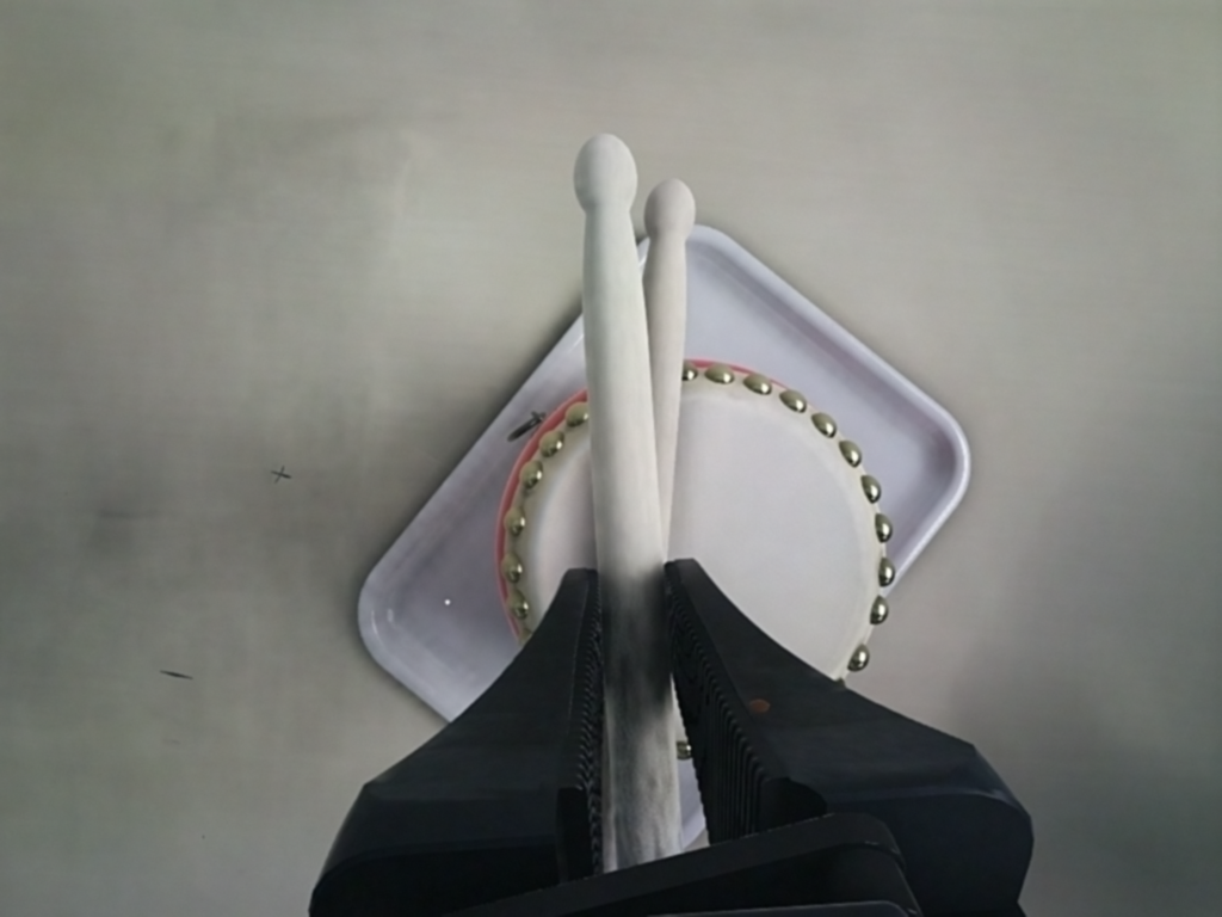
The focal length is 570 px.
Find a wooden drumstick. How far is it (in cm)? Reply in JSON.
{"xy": [643, 591], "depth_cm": 11.6}
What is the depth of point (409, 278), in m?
0.283
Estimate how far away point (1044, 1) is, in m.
0.289
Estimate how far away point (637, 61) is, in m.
0.287
